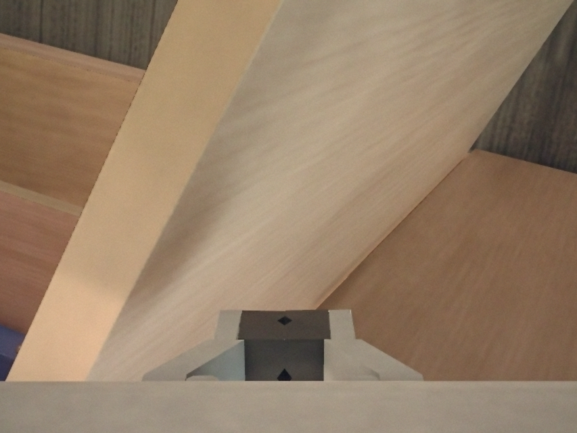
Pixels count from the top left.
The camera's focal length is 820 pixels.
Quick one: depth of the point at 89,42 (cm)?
120
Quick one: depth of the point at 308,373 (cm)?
17
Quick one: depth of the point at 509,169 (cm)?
90
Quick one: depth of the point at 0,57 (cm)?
118
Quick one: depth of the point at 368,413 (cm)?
12
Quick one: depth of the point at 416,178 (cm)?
60
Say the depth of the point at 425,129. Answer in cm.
45
